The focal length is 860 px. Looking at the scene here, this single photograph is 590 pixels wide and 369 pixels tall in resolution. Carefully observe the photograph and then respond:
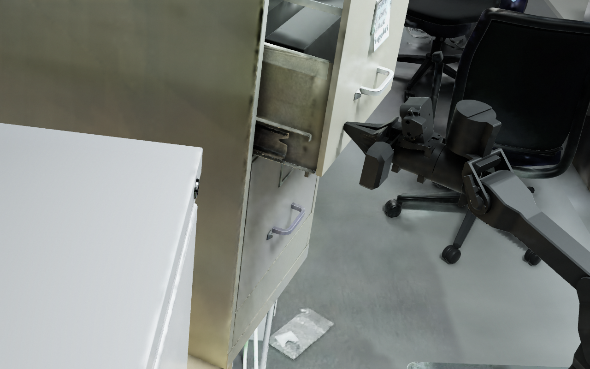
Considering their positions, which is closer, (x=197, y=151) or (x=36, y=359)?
(x=36, y=359)

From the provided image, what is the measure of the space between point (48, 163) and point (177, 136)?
0.536m

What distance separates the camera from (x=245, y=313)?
1.543m

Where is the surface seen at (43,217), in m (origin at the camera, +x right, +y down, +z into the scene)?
(-0.213, 0.028, 0.731)

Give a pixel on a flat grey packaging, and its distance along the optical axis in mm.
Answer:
(292, 345), 2875 mm

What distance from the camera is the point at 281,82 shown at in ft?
4.075

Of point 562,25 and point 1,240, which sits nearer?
point 1,240

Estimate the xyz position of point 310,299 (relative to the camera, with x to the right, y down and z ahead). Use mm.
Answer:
(55, 410, 3091)

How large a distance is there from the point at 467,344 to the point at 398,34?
177.0 cm

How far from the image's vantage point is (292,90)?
1.242m

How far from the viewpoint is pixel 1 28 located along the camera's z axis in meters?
1.368

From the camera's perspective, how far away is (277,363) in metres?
2.805

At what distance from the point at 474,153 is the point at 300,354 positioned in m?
1.768

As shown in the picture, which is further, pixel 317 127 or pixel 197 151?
pixel 317 127

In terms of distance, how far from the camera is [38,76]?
1384mm

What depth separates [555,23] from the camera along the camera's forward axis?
2928 mm

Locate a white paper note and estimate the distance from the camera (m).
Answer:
(384, 11), 1.315 m

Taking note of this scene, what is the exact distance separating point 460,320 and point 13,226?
2.554 meters

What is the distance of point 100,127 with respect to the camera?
1384mm
